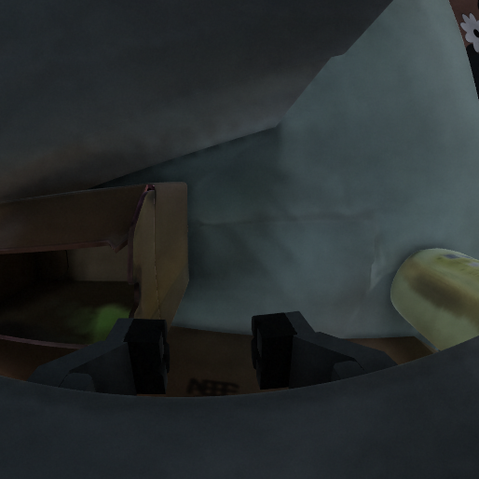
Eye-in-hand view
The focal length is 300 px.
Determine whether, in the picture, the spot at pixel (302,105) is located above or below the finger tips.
The spot at pixel (302,105) appears above the finger tips in the picture.
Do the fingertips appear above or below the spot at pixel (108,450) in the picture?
The fingertips appear above the spot at pixel (108,450) in the picture.
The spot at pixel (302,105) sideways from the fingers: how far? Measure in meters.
Looks like 0.107 meters to the right.
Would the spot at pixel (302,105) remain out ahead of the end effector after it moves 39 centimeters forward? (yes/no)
No.
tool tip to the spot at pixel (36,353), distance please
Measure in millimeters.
Around 238 millimeters, I'd say.
